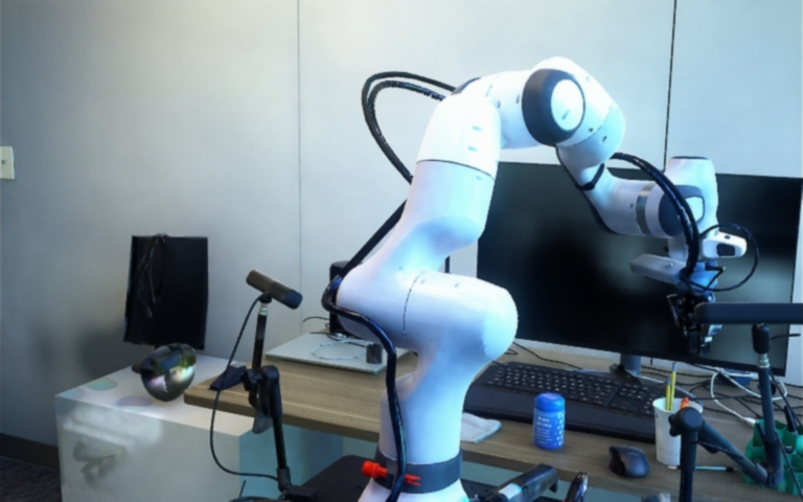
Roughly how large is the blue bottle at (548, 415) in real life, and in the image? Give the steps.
Physical span ≈ 10.9 cm
Endpoints: (548, 393), (548, 450)
Span in the image = 450 - 393 = 57 px
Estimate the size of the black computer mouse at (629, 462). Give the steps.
Physical span ≈ 7.1 cm
Endpoints: (608, 462), (647, 462)
Span in the image = 647 - 608 = 39 px
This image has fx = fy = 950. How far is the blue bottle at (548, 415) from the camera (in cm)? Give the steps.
Distance = focal length * physical span / span in the image = 950 * 10.9 / 57 = 181.7 cm
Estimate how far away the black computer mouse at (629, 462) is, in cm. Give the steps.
Distance = focal length * physical span / span in the image = 950 * 7.1 / 39 = 172.9 cm
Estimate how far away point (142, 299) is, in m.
2.77
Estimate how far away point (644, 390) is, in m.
2.02
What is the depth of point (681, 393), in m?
2.01
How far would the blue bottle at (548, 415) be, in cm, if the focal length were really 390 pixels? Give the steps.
Distance = focal length * physical span / span in the image = 390 * 10.9 / 57 = 74.6 cm
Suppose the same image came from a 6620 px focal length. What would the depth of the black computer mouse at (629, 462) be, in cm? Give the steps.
Distance = focal length * physical span / span in the image = 6620 * 7.1 / 39 = 1205.2 cm
